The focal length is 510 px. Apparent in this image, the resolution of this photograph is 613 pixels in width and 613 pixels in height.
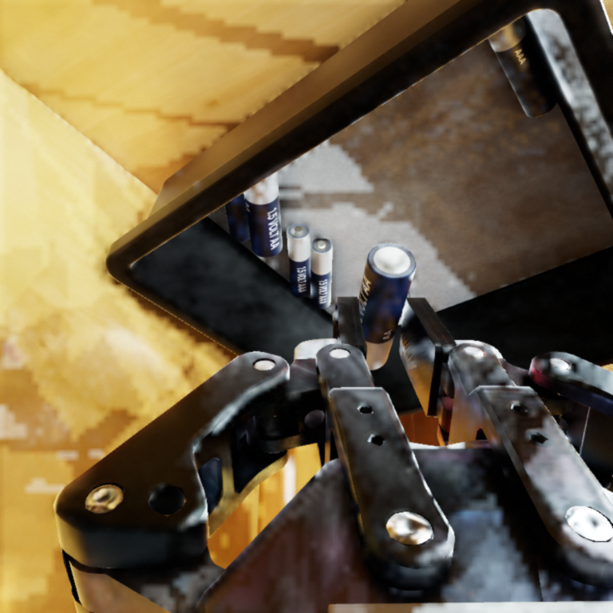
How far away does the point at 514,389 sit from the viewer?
0.334 feet

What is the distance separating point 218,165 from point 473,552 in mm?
149

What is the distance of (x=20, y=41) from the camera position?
6.83 inches

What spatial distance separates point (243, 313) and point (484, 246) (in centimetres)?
11.4

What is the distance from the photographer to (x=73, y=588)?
8.6 centimetres

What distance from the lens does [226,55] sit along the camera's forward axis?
17.7cm

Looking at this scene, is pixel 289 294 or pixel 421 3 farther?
pixel 289 294

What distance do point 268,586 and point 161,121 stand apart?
0.182 metres

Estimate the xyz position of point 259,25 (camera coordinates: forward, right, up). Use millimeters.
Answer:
(168, -15, 92)

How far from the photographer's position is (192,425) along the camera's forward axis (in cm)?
9.7

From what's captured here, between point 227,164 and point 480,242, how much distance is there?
12.9 cm

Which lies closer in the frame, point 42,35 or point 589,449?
point 589,449

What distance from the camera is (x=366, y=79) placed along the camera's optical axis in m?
0.126

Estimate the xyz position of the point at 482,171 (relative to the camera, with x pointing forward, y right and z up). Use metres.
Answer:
(0.201, 0.069, 0.053)

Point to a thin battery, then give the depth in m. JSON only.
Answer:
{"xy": [516, 41], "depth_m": 0.151}

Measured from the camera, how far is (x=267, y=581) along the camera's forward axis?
0.227 ft

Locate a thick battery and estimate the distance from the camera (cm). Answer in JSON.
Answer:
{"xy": [389, 279], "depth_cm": 14.1}

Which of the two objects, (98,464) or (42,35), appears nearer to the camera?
(98,464)

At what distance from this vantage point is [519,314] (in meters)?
0.249
